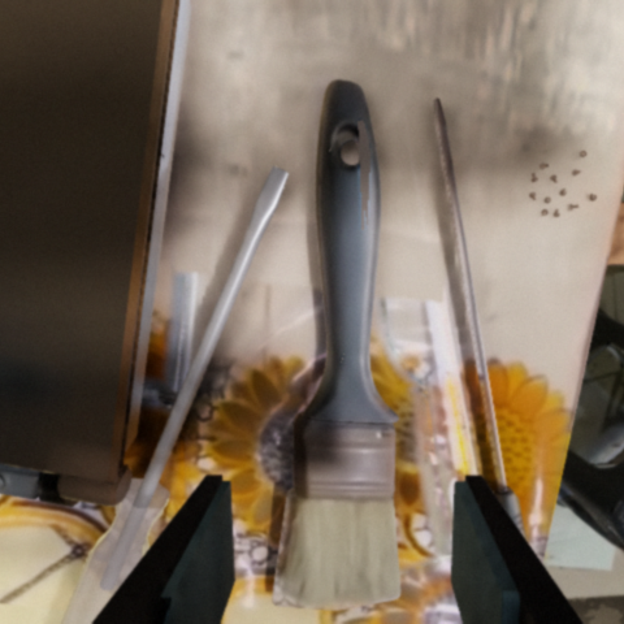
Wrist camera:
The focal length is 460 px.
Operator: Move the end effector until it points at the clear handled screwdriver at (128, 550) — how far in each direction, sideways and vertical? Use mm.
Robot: 84 millimeters left, then 43 millimeters down.
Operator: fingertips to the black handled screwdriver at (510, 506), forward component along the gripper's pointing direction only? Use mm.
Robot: 58 millimeters.
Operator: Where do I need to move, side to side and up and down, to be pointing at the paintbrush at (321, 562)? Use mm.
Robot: 10 millimeters left, then 54 millimeters down.
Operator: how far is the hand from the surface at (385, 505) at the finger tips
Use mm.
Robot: 66 millimeters.
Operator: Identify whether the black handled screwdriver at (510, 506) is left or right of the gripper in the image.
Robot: Right.
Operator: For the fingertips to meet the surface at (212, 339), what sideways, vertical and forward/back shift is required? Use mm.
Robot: 48 millimeters left, then 38 millimeters up, then 55 millimeters forward.
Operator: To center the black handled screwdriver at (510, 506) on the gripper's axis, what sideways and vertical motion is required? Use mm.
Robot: 64 millimeters right, then 29 millimeters down.
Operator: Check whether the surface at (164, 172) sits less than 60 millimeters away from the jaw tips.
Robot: No.
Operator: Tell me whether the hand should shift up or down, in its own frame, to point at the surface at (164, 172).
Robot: Up.
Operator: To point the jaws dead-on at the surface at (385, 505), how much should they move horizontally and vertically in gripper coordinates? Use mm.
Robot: 15 millimeters right, then 28 millimeters down.
